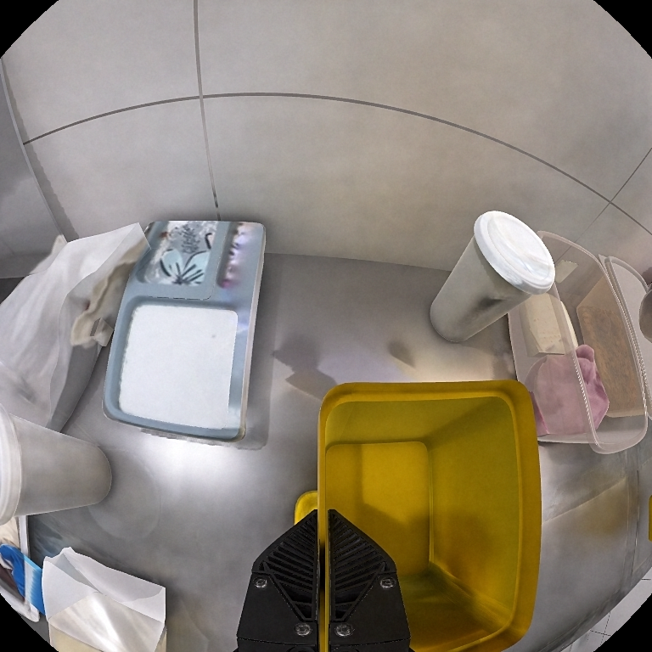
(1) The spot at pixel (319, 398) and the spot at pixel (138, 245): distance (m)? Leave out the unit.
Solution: 0.221
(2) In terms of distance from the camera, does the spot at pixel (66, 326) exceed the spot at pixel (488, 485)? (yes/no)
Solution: Yes
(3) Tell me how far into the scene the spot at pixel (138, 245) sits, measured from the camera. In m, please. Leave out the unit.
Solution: 0.223
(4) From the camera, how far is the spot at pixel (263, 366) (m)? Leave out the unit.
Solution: 0.264
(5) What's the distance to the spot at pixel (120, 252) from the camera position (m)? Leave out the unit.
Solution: 0.207
